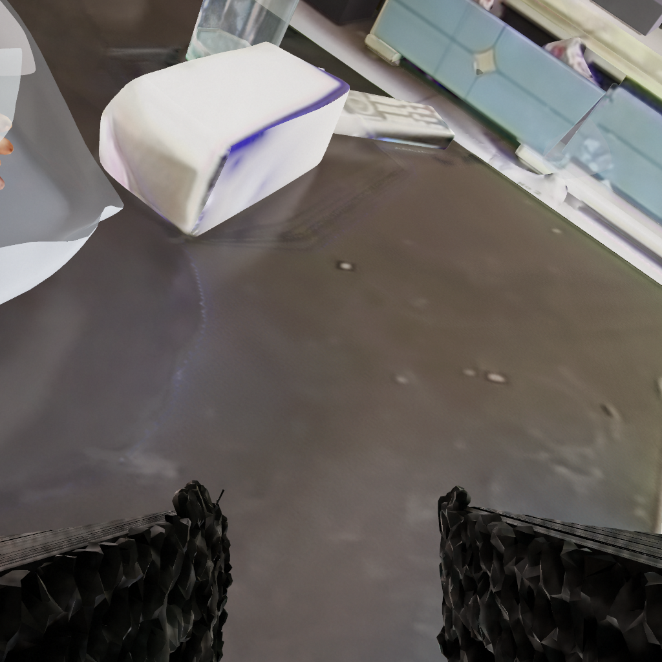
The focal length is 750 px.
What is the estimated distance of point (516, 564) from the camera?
63 mm

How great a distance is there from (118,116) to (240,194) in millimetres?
75

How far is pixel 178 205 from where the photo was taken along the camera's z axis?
1.271ft

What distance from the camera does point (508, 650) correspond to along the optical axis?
0.215 ft

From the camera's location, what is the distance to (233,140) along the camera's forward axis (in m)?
0.367

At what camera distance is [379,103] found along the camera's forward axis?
1.969ft

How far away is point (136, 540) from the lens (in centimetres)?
6.4

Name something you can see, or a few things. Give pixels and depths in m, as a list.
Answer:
- white tissue box (233, 119): 0.382 m
- remote control (396, 126): 0.589 m

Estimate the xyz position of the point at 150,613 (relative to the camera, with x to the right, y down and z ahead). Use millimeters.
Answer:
(-15, 24, 63)

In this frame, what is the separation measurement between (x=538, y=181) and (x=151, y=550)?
1.721 m

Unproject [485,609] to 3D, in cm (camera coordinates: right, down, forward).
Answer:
(1.5, 2.7, 7.2)

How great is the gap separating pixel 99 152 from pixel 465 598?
380 mm

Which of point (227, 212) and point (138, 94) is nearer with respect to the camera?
point (138, 94)

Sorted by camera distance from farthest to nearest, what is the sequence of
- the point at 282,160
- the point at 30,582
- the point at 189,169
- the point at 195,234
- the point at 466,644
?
the point at 282,160 → the point at 195,234 → the point at 189,169 → the point at 466,644 → the point at 30,582

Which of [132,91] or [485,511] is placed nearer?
[485,511]

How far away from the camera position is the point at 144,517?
0.078m

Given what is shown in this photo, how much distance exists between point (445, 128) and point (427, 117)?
18 mm

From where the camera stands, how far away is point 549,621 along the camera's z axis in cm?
5.6
